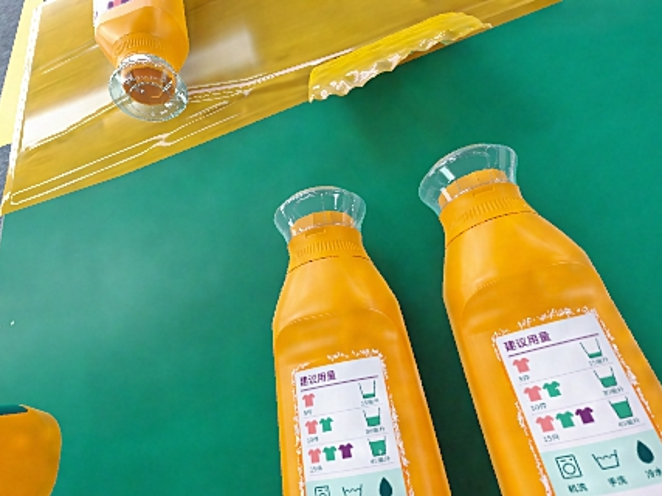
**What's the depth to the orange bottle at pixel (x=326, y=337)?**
211 mm

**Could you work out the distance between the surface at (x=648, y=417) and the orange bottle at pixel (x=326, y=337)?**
147 mm

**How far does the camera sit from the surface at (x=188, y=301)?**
315 mm

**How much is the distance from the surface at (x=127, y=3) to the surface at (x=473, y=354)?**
404 mm

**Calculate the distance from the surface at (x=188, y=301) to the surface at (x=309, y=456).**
169 mm

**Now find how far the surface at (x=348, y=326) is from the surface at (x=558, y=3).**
325 mm

